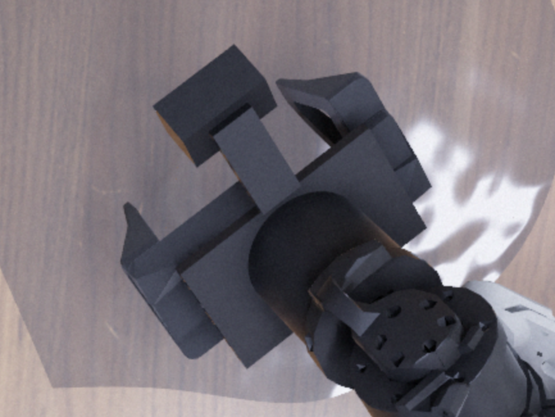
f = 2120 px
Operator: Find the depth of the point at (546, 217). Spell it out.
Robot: one thousand one hundred fifteen millimetres
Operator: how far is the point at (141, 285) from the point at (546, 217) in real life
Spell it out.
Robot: two hundred eighty-eight millimetres
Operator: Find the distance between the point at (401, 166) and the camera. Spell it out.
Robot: nine hundred fifty millimetres
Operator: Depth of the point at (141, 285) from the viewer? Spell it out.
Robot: nine hundred ten millimetres
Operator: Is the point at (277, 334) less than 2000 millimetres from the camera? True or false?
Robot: true
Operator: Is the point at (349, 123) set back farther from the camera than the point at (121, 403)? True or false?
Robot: false
